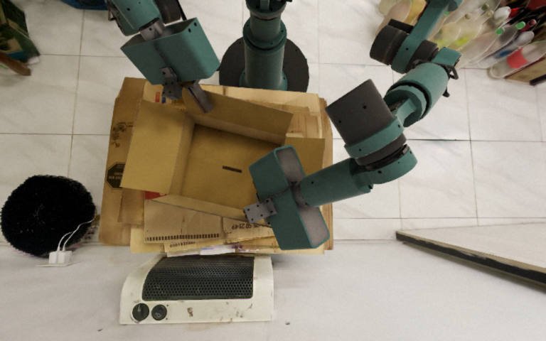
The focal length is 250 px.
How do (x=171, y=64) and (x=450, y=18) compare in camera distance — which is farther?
(x=450, y=18)

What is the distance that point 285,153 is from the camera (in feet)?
1.219

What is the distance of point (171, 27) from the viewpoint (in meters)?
0.377

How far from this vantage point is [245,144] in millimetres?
638

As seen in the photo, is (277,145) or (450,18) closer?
(277,145)

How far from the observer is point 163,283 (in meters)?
0.563

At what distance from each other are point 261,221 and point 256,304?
0.223m

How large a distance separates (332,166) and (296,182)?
0.065 meters

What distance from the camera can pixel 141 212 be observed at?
625mm

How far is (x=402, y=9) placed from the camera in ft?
4.516

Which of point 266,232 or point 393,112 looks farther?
point 266,232

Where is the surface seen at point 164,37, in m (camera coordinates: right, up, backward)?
(-0.156, 0.192, -0.357)

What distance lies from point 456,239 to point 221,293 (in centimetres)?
115.6

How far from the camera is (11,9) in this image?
1.446 m

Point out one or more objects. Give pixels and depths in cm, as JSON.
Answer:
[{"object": "plastic bottle", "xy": [471, 50], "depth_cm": 145.2}, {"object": "white door", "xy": [487, 241], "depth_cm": 109.5}, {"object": "flat carton", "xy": [267, 239], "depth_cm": 64.1}, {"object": "white boxy appliance", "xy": [222, 279], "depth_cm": 57.4}, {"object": "black fluffy round stool", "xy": [30, 229], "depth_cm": 107.5}]

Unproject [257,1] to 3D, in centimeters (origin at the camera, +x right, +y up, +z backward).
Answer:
(-4.4, 48.8, -71.4)

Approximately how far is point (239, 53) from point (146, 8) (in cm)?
103.4

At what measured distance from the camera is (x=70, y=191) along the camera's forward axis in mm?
1114
